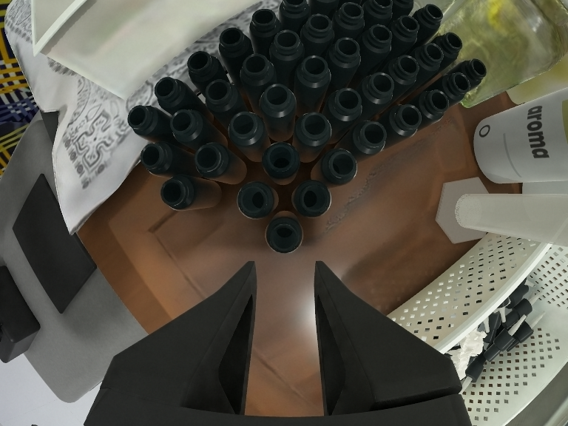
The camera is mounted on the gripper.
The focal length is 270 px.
Operator: Camera distance of the small black bottle near column 283, row 225, in mm?
Robot: 119
Operator: Tell me the distance from the viewpoint to the black pump near column 513, row 315. I need it in mm.
Robot: 162
Operator: Looking at this photo, what's the depth of the white measuring cylinder near column 475, row 217, in mm?
Robot: 152
Operator: Measure how far the white measuring cylinder near column 475, row 217 and the black pump near column 513, row 315 are from each other. I need it in mm.
Robot: 110
Operator: what depth is the surface at column 296, row 113 at
I need it in mm.
Robot: 174
Operator: What is the distance between the camera and the surface at column 384, row 120, in mm?
Robot: 130
Operator: What's the depth to the surface at column 517, row 348, in mm?
Robot: 161
Operator: How far from the camera would you say the surface at column 55, row 77 is, in mm?
Robot: 169
